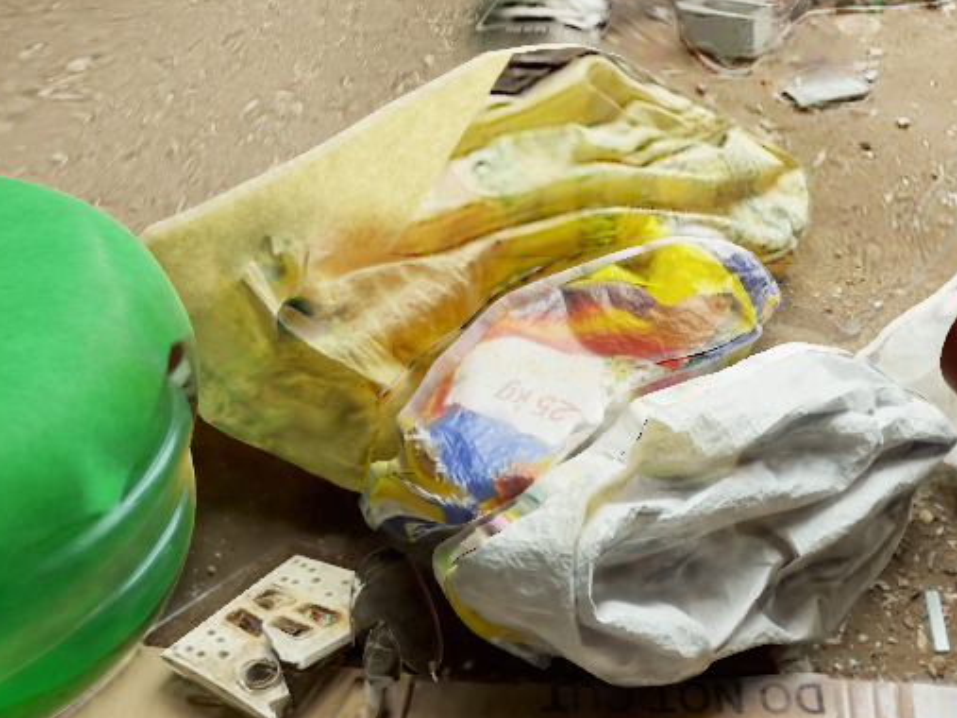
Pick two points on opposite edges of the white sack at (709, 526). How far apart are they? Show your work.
Physical span ~ 20.1 cm
Endpoints: (625, 411), (796, 644)
Span in pixels = sqrt((796 - 625)**2 + (644 - 411)**2) = 289 px
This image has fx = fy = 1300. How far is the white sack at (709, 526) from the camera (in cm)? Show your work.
Depth = focal length * physical span / span in pixels = 1300 * 20.1 / 289 = 90.4 cm
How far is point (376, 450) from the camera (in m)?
1.055
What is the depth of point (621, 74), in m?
1.341
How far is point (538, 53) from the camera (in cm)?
132.3
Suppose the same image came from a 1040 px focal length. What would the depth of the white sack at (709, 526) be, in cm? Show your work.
Depth = focal length * physical span / span in pixels = 1040 * 20.1 / 289 = 72.3 cm
